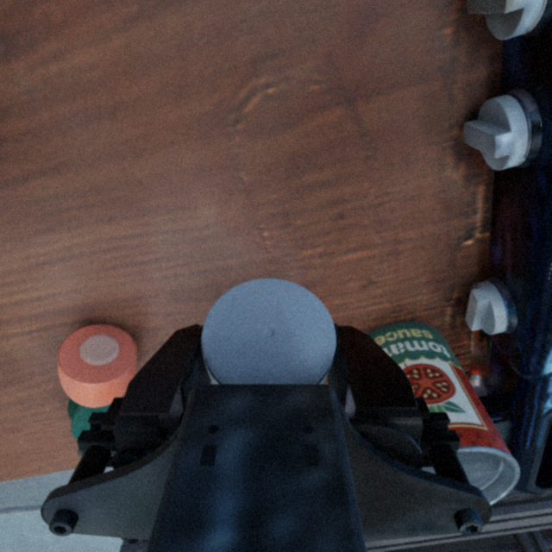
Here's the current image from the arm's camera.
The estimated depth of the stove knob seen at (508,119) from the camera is 0.146 m.
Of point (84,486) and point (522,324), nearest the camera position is point (84,486).
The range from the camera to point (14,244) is 0.194 m.
